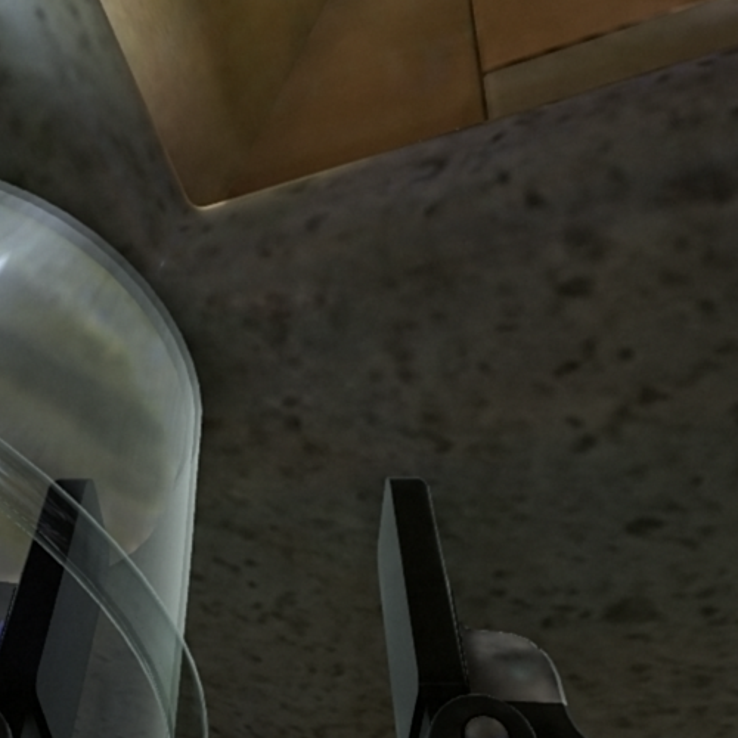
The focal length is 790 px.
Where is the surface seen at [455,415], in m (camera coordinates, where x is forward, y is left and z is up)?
(0.162, -0.017, -0.009)

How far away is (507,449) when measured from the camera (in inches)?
6.54

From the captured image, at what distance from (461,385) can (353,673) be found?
102 mm

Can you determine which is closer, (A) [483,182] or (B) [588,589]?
(A) [483,182]

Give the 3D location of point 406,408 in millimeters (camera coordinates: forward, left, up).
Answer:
(162, -7, -8)

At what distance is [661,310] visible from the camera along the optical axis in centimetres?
14.5

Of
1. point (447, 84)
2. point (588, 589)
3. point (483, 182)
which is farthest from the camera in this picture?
point (447, 84)

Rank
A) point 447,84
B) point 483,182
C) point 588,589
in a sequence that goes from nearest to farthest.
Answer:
point 483,182 → point 588,589 → point 447,84

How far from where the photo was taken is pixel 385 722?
230 mm

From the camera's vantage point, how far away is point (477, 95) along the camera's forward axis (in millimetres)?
257

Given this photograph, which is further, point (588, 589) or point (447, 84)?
point (447, 84)

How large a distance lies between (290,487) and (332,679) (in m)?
0.07

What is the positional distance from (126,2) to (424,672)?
196 millimetres

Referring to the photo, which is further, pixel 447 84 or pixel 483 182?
pixel 447 84

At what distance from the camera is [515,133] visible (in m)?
0.14

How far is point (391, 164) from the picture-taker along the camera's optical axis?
0.475ft

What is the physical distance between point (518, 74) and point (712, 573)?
16.2 centimetres

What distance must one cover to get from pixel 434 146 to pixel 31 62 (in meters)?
0.07

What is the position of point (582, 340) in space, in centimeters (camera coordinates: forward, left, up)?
(15.0, -3.8, 0.5)

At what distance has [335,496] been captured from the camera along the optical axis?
0.584 feet

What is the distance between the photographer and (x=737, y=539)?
176 mm

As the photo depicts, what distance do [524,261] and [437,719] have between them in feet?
0.26

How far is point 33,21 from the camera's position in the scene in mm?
125
